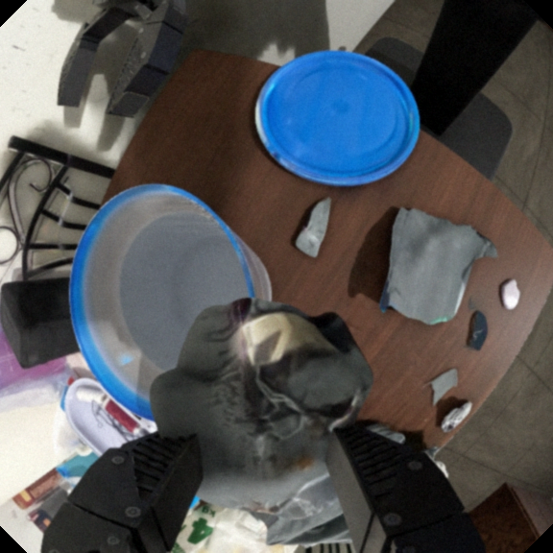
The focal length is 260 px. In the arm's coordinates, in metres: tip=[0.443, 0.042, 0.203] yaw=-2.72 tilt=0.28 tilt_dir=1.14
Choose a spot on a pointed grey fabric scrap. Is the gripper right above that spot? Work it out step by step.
Pointed grey fabric scrap: at (315, 219)
Going straight down, the gripper lands at: (305, 335)
Error right in the picture ~ 0.011 m
Error up in the picture ~ 0.127 m
Picture right, in the arm's axes = (cos(yaw), sin(yaw)) = (cos(-2.72), sin(-2.72)) = (-0.912, -0.409)
Picture up, in the arm's axes = (-sin(yaw), cos(yaw)) = (0.409, -0.912)
Move = error right * picture right + error up * picture up = 0.011 * (-0.912, -0.409) + 0.127 * (0.409, -0.912) = (0.042, -0.120) m
New position = tip + move = (0.443, 0.042) + (0.042, -0.120) = (0.485, -0.078) m
Length of the move = sqrt(0.042**2 + (-0.120)**2) = 0.127 m
Lined up (within 0.02 m)? 0.127 >= 0.02, so no
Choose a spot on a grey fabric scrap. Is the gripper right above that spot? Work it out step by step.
Grey fabric scrap: at (415, 272)
Going straight down, the gripper lands at: (305, 335)
Error right in the picture ~ 0.113 m
Error up in the picture ~ 0.074 m
Picture right, in the arm's axes = (cos(yaw), sin(yaw)) = (cos(-2.72), sin(-2.72)) = (-0.912, -0.409)
Picture up, in the arm's axes = (-sin(yaw), cos(yaw)) = (0.409, -0.912)
Move = error right * picture right + error up * picture up = 0.113 * (-0.912, -0.409) + 0.074 * (0.409, -0.912) = (-0.073, -0.114) m
New position = tip + move = (0.443, 0.042) + (-0.073, -0.114) = (0.370, -0.072) m
Length of the move = sqrt((-0.073)**2 + (-0.114)**2) = 0.135 m
Lined up (within 0.02 m)? 0.135 >= 0.02, so no
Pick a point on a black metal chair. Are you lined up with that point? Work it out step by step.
Black metal chair: at (38, 149)
Going straight down, the gripper lands at: (305, 335)
Error right in the picture ~ -0.328 m
Error up in the picture ~ 0.242 m
Picture right, in the arm's axes = (cos(yaw), sin(yaw)) = (cos(-2.72), sin(-2.72)) = (-0.912, -0.409)
Picture up, in the arm's axes = (-sin(yaw), cos(yaw)) = (0.409, -0.912)
Move = error right * picture right + error up * picture up = -0.328 * (-0.912, -0.409) + 0.242 * (0.409, -0.912) = (0.398, -0.087) m
New position = tip + move = (0.443, 0.042) + (0.398, -0.087) = (0.841, -0.045) m
Length of the move = sqrt(0.398**2 + (-0.087)**2) = 0.407 m
Lined up (within 0.02 m)? 0.407 >= 0.02, so no
